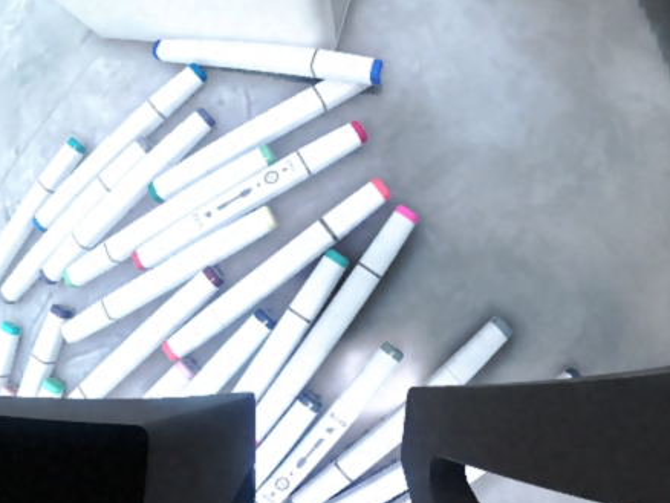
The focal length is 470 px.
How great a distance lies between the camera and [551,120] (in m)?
0.255

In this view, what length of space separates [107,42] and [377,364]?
0.947 ft

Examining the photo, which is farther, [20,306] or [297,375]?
[20,306]

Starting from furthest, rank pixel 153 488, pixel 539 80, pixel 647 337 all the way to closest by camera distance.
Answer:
pixel 539 80
pixel 647 337
pixel 153 488

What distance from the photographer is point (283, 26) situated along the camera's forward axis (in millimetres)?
232

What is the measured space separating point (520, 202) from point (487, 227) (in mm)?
25

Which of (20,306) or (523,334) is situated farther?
(20,306)

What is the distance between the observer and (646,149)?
247 mm

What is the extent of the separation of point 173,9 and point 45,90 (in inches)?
5.63

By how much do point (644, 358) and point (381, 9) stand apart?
0.876ft

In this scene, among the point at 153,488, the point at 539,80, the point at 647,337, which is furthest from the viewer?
the point at 539,80

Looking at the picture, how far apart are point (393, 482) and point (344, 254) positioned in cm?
12.6

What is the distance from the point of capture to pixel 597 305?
24.1 centimetres

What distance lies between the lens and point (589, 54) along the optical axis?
0.257m

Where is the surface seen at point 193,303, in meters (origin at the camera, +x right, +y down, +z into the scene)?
(-0.077, 0.029, 0.249)

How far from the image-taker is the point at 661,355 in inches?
9.16

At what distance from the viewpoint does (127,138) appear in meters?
0.265

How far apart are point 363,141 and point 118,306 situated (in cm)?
17.0

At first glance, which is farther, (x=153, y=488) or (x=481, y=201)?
(x=481, y=201)

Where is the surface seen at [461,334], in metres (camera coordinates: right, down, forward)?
(0.069, 0.044, 0.247)

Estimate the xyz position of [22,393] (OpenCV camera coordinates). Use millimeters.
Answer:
(-204, 97, 252)

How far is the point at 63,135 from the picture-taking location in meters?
0.287

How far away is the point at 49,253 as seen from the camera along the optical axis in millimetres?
263
